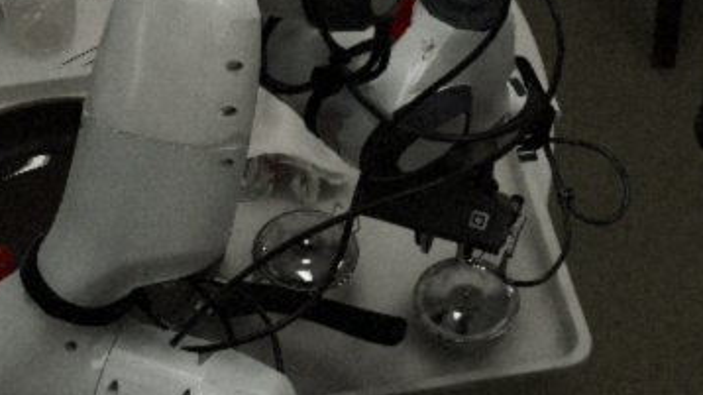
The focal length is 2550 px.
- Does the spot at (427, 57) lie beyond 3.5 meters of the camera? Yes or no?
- No.
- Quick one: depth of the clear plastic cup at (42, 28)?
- 2.55 meters.
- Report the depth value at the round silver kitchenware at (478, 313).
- 2.36 meters.
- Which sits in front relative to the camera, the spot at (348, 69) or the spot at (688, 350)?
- The spot at (348, 69).
